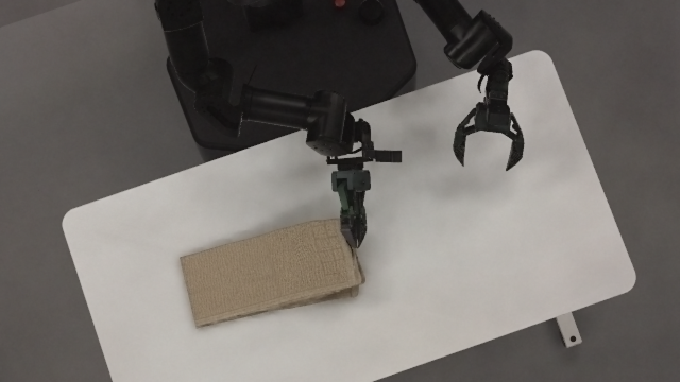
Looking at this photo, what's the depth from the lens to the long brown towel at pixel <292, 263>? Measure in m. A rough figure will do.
4.4
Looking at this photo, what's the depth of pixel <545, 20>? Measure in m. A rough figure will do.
5.4
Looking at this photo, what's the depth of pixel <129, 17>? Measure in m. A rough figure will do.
5.4
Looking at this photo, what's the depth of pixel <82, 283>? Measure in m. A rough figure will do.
4.4
